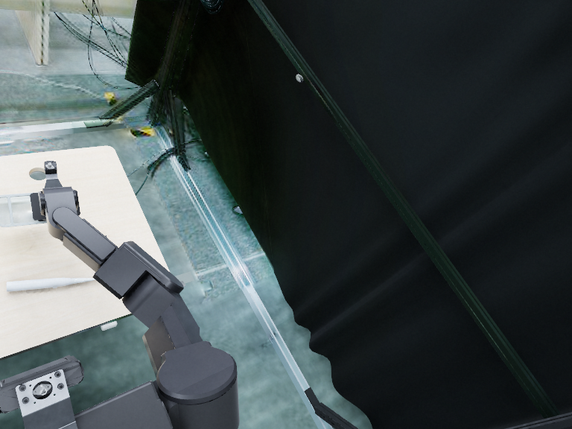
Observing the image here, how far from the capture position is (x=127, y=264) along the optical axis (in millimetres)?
930

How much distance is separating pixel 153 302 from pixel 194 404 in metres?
0.37

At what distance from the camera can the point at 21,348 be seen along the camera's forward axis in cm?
102.9

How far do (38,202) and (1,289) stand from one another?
0.859ft

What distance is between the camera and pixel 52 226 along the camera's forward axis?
919 mm

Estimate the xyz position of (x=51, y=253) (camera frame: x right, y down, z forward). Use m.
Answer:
(-0.649, 0.108, 1.187)

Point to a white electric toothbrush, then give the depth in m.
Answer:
(55, 283), 1.126 m

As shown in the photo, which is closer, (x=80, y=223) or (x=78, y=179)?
(x=80, y=223)

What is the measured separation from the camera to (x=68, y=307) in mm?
1128

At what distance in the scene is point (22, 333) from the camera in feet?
3.44

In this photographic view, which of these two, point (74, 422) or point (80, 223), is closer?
point (74, 422)

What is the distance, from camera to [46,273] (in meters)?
1.15

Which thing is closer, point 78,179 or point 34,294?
point 34,294

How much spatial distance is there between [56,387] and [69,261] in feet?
2.50

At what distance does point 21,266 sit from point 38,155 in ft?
1.28

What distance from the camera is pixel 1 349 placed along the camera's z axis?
1011mm

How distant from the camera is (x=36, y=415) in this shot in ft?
1.64

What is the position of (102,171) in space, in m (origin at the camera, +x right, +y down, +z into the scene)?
(-0.602, -0.140, 1.407)
